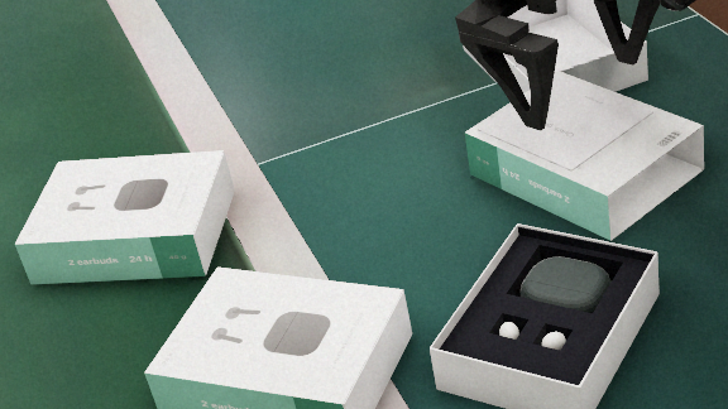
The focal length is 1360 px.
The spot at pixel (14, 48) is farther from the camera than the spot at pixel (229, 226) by 27.9 cm.
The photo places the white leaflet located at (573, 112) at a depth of 93.3 cm.
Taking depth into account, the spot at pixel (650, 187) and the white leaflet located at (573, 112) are 7.3 cm apart.
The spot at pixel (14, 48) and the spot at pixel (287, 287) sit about 52.7 cm from each other.
